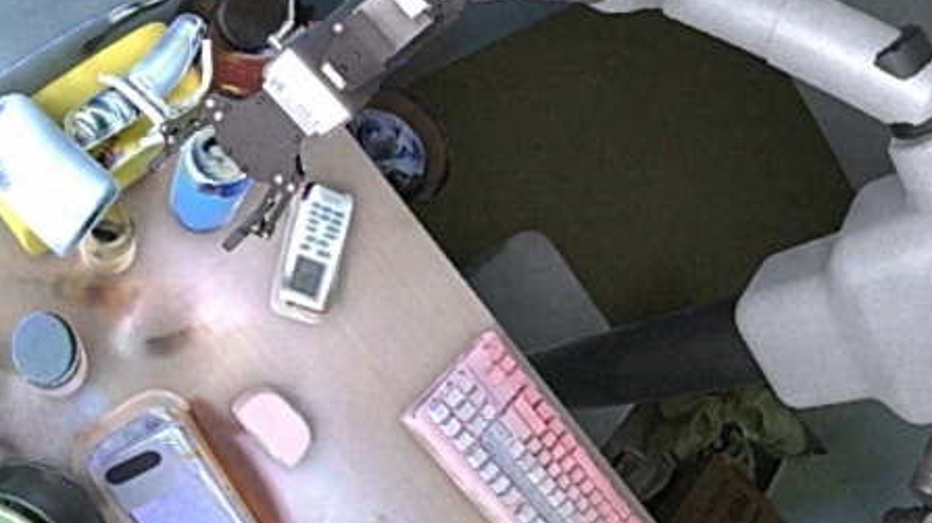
What is the real-world size of the white remote control at its longest? Use cm.
13.4
